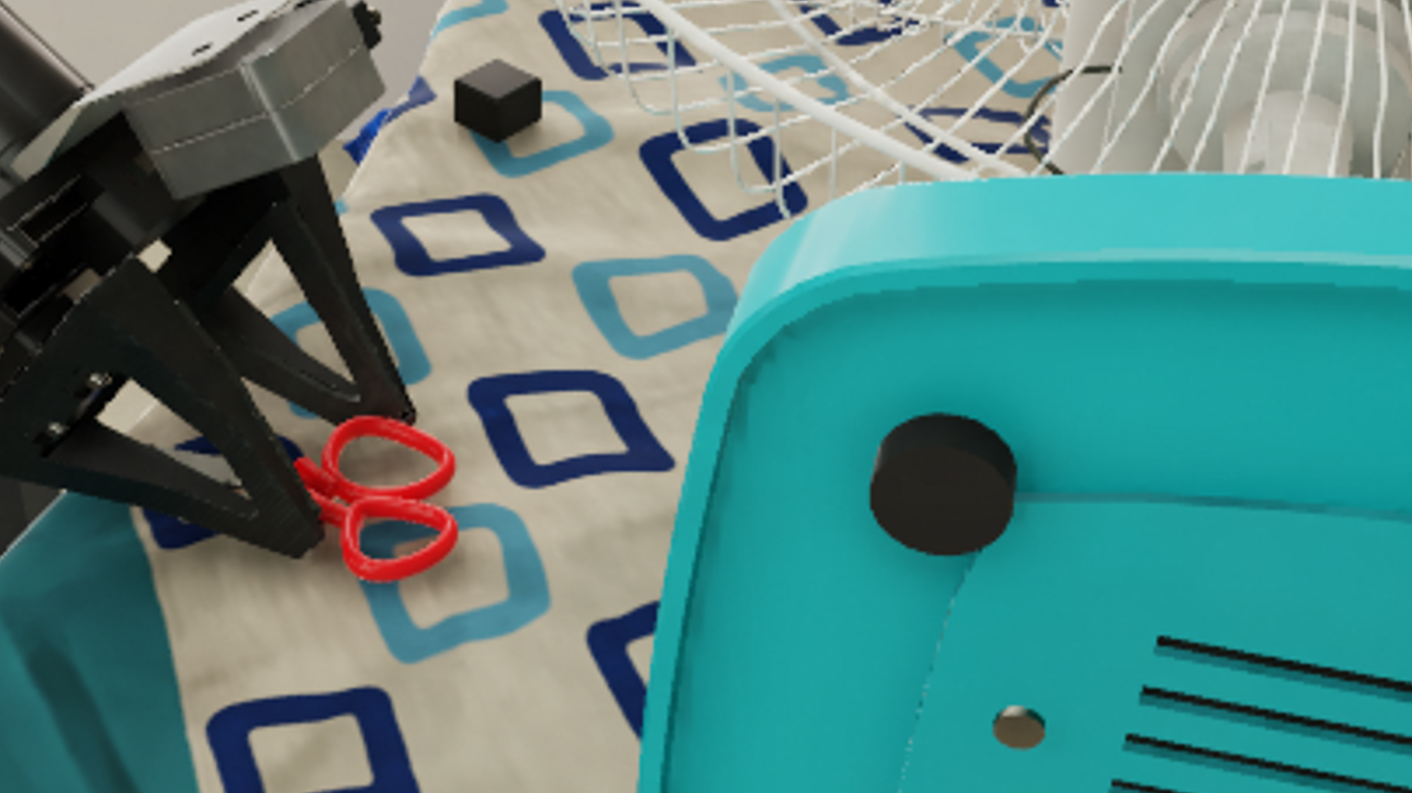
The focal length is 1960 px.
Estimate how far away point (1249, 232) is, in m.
0.18
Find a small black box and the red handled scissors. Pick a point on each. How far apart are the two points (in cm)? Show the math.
Small black box: at (480, 103), depth ≈ 62.8 cm
Red handled scissors: at (319, 487), depth ≈ 48.1 cm
Offset across the image ≈ 12.6 cm
Depth offset = 62.8 − 48.1 = 14.7 cm
Total distance = √(offset across the image² + depth offset²) = √(12.6² + 14.7²) = 19.4 cm
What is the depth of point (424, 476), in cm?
50.7
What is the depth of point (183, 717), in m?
0.44
